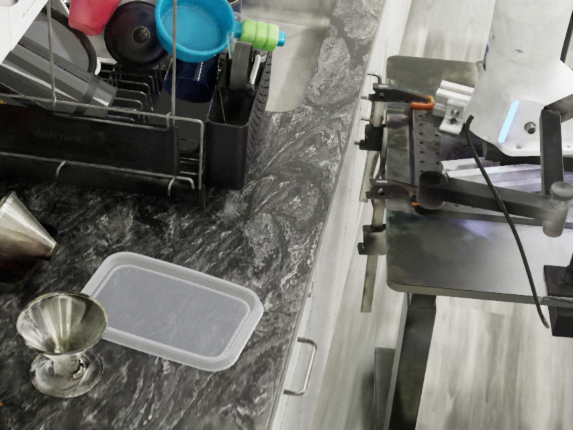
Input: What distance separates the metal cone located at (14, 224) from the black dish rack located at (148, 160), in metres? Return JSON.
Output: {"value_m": 0.21}
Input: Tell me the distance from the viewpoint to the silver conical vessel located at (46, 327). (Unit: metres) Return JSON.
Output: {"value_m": 1.43}
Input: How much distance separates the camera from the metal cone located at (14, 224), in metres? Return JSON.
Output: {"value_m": 1.54}
